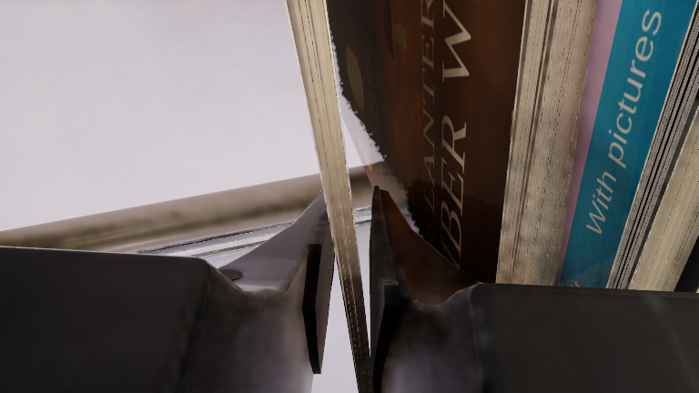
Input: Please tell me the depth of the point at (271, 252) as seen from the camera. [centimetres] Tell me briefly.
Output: Somewhere near 9.0 cm.
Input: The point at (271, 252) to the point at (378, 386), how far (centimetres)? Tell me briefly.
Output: Approximately 4.9 cm.
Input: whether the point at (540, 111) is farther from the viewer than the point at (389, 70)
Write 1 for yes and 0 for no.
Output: 0
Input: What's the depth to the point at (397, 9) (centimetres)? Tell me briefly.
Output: The camera is 10.9 cm from the point at (397, 9).
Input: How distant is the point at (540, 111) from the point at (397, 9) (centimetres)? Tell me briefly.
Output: Estimated: 5.6 cm.
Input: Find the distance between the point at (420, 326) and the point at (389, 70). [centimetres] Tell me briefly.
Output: The distance is about 8.9 cm.
